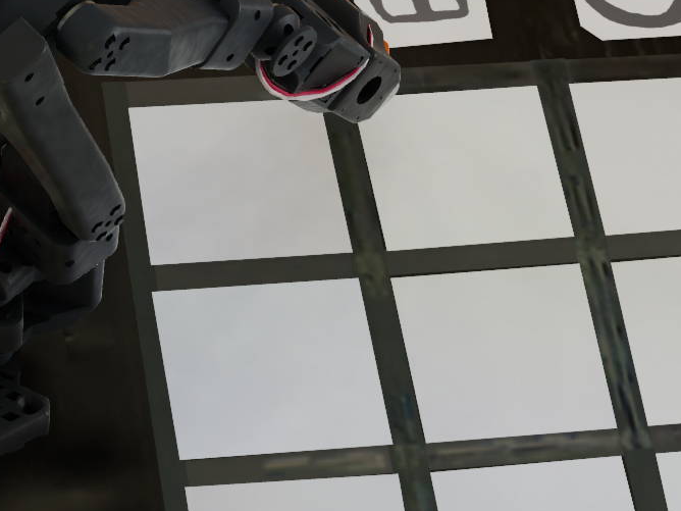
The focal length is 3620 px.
The spot at pixel (35, 15) has a depth from the camera of 1.33 m.
The spot at pixel (332, 190) has a depth from the camera of 1.62 m.
The spot at pixel (298, 457) has a depth from the camera of 1.54 m.
The spot at pixel (15, 207) has a depth from the camera of 1.45 m.
